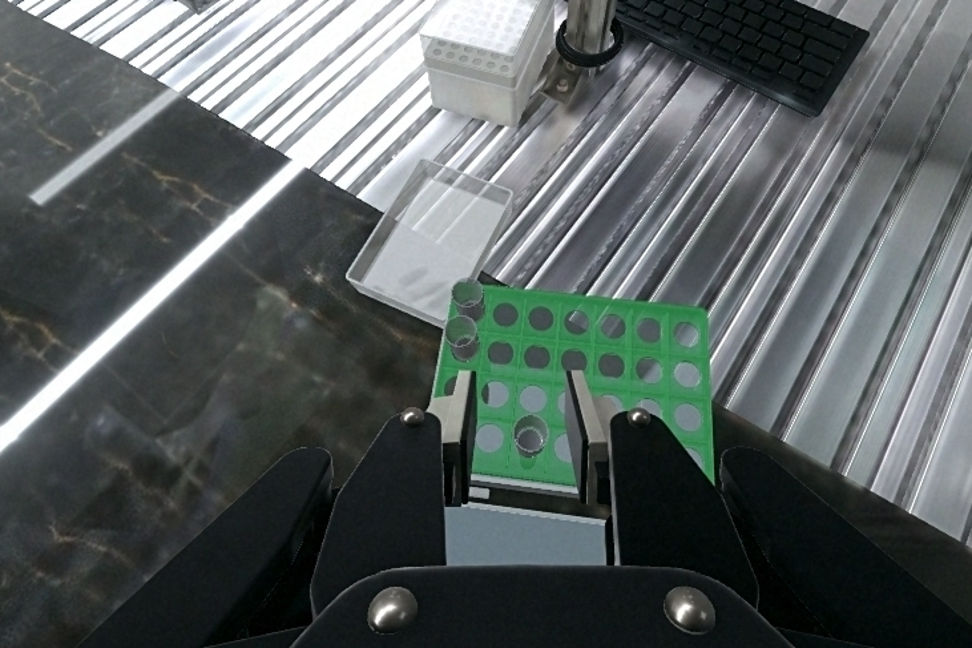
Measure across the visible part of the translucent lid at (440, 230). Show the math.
Actual size ≈ 11.9 cm
Edge pixels: (392, 306), (474, 177)
Size in the image = √((474 - 392)² + (306 - 177)²) = 153 px
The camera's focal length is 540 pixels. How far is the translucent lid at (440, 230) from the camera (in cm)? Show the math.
Depth = focal length × actual size / size in the image = 540 × 11.9 / 153 = 42.0 cm
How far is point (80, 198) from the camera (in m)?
0.45
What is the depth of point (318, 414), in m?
0.36
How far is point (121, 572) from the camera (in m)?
0.33
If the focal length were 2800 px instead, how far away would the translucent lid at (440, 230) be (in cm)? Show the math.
Depth = focal length × actual size / size in the image = 2800 × 11.9 / 153 = 217.8 cm
